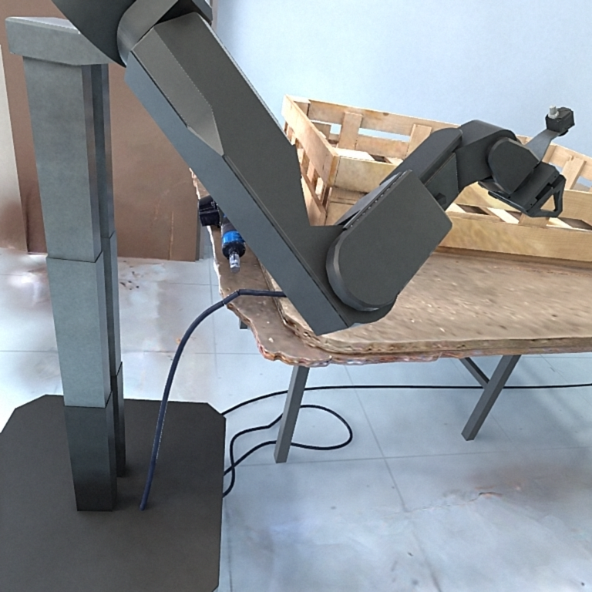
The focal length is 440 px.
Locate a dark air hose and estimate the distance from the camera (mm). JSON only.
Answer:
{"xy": [166, 389], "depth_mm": 954}

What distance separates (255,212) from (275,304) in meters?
0.520

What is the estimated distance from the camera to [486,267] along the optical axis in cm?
122.4

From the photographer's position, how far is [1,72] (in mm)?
2097

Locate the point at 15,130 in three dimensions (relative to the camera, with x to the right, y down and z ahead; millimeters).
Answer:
(-1400, -824, 2191)

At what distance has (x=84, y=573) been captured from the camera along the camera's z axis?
0.940 meters

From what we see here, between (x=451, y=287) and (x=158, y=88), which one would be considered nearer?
(x=158, y=88)

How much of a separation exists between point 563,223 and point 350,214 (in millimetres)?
1471

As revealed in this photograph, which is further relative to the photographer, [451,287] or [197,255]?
[197,255]

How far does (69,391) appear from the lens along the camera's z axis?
85.5 cm

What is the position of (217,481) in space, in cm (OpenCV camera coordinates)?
(-21.0, 49.8, 118.1)

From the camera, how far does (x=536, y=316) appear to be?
1.027 m

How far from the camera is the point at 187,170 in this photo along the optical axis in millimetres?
2456

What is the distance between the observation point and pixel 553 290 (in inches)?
46.04

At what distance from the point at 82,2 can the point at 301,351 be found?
58.2cm

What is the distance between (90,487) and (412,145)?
1.826 metres

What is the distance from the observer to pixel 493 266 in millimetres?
1244

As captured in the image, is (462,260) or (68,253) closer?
(68,253)
